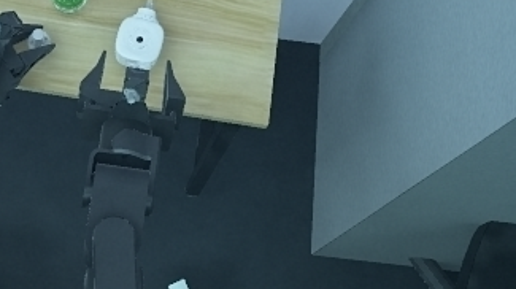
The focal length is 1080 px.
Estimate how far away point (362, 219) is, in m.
1.690
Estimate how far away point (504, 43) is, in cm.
118.2
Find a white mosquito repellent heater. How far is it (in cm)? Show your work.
Location: (143, 53)
Opposite edges: (117, 34), (163, 34)
Size in pixels = 163 − 117 = 46 px
Physical size ≈ 6.0 cm
Distance = focal length × physical size ÷ size in pixels = 1080 × 6.0 ÷ 46 = 140.9 cm
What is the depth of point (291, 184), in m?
2.084
